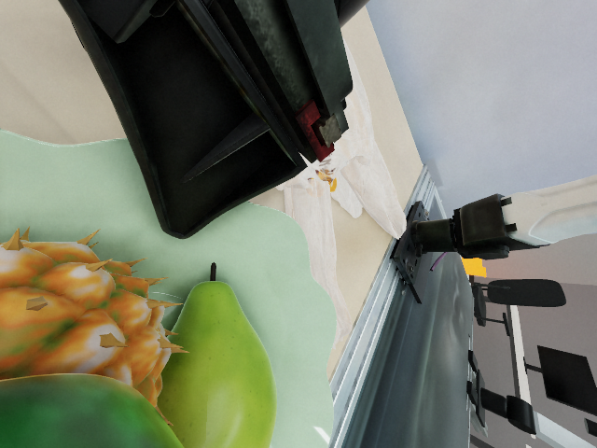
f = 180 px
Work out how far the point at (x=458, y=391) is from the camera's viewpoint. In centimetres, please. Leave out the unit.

44.6

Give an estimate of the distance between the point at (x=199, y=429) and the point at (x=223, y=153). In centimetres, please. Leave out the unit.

10.2

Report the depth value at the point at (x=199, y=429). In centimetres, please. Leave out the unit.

6.4

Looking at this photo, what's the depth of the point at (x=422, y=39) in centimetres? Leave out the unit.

41.7

